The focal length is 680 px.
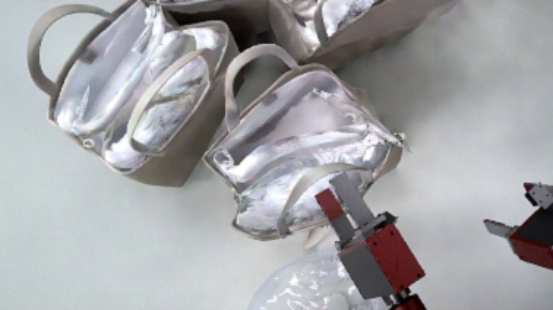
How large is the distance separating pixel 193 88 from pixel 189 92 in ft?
0.033

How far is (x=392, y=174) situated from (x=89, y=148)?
57.6 cm

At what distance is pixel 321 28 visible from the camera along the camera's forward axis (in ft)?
3.302

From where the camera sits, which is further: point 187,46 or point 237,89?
point 237,89

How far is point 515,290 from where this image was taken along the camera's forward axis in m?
1.273

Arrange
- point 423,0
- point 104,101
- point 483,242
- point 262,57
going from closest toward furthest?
point 423,0 < point 104,101 < point 483,242 < point 262,57

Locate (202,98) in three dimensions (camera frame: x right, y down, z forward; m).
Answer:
(-0.117, -0.090, 1.072)

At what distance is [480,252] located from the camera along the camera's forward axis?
1.287 metres

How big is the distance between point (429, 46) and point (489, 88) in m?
0.144

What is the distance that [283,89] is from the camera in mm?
1096

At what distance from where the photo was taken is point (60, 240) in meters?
1.394

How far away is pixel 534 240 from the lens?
0.949 metres

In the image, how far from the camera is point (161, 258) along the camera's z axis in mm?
1364

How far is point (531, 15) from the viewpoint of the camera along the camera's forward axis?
1311mm

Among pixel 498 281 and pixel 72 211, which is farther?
pixel 72 211

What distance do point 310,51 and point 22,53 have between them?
0.684 m

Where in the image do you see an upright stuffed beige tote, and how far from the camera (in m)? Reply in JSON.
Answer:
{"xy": [306, 106], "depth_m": 1.148}

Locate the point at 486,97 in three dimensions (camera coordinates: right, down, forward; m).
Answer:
(0.411, -0.114, 1.309)
